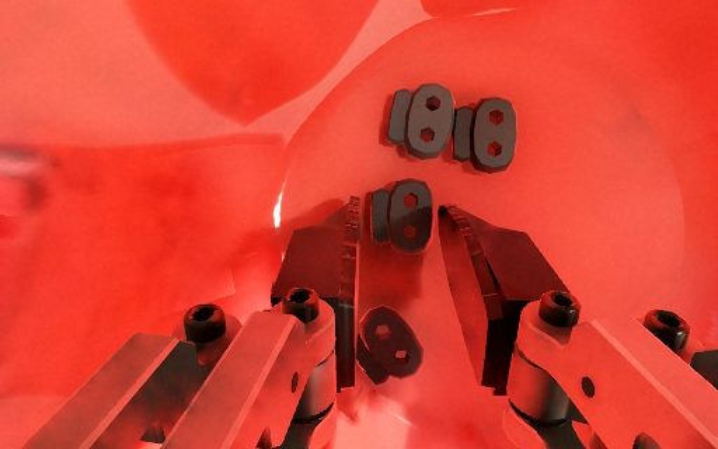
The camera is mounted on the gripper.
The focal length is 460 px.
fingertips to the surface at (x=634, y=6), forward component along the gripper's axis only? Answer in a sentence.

That'd be 1.7 centimetres.

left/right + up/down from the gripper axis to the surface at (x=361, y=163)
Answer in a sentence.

Go 1.1 centimetres left and 1.1 centimetres up.

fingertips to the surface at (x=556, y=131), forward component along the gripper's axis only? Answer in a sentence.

That'd be 1.5 centimetres.

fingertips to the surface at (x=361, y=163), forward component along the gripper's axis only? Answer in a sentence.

That'd be 1.1 centimetres.

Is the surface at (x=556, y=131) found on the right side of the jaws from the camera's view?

Yes.

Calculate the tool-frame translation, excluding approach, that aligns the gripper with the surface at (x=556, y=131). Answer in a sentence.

Shift 4.7 centimetres right and 2.0 centimetres up.

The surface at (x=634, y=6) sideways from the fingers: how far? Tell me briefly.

6.3 centimetres right, more or less.

